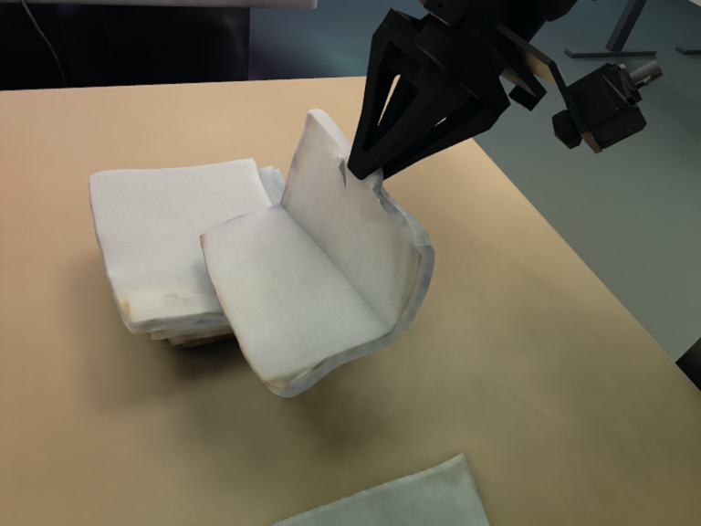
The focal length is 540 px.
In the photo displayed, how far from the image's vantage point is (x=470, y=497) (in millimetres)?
372

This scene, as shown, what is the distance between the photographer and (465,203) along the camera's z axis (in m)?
0.619

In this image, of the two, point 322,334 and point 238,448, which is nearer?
point 322,334

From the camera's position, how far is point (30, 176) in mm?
539

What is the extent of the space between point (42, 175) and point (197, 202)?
207 millimetres

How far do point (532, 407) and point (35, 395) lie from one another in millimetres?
375

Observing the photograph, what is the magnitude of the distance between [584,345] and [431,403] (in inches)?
6.63

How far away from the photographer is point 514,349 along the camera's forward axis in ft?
1.564

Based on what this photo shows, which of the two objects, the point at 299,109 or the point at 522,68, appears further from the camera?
the point at 299,109

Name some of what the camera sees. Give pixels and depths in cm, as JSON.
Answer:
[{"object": "folded towel", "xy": [332, 278], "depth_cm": 36.1}]

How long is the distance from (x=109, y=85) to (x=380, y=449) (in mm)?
1019

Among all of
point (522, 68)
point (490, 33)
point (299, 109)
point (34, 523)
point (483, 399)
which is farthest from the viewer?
point (299, 109)

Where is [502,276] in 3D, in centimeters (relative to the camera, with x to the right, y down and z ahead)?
(15.3, 1.3, 54.1)

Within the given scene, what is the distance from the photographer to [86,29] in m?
1.021

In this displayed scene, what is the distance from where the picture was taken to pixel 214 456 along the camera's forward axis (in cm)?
36.9

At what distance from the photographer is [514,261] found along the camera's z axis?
56.0cm

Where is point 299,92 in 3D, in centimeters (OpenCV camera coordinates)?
(-7.0, -23.4, 74.1)

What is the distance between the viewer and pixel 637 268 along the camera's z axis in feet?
5.792
